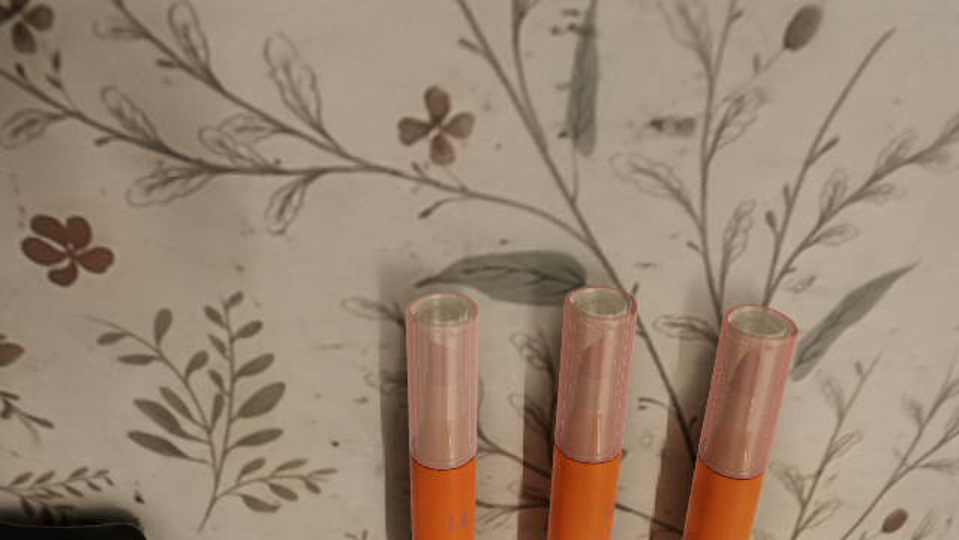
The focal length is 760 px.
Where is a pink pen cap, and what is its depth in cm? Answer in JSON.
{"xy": [749, 428], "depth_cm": 16.0}
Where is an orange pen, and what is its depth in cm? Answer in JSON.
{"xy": [574, 500], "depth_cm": 16.9}
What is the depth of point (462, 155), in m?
0.15
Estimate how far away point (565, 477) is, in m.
0.17
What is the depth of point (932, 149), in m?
0.15
